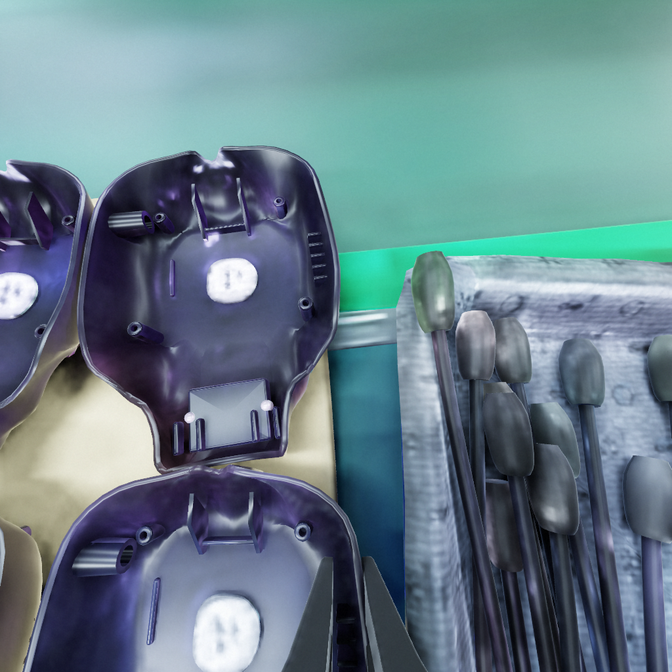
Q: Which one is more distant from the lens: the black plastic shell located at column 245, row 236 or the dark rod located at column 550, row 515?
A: The farther one is the black plastic shell.
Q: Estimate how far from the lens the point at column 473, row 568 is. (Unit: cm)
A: It's about 10.2 cm away.
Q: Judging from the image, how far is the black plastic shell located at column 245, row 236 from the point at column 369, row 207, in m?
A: They're about 0.092 m apart.
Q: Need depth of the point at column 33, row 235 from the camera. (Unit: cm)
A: 14.0 cm or so.
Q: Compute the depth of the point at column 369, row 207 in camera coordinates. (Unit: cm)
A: It's roughly 19.3 cm from the lens.
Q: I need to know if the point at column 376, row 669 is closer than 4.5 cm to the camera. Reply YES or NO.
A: NO.
